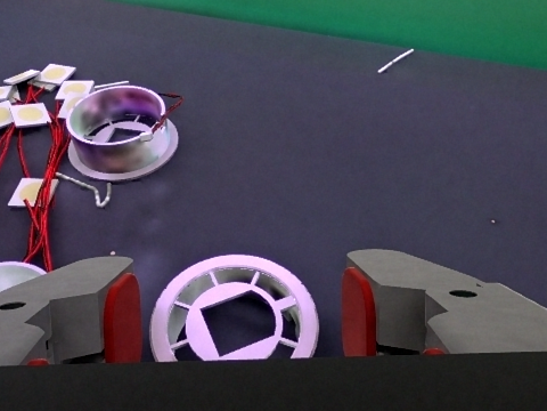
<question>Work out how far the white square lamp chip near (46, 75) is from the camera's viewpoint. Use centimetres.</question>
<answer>31 centimetres.</answer>
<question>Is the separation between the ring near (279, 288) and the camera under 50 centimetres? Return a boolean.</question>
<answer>True</answer>
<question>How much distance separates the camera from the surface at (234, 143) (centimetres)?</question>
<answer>27 centimetres.</answer>
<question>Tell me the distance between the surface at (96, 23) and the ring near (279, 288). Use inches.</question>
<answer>11 inches.</answer>
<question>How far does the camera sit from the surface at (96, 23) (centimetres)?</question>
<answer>36 centimetres.</answer>
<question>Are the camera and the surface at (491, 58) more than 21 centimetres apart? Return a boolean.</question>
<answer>True</answer>
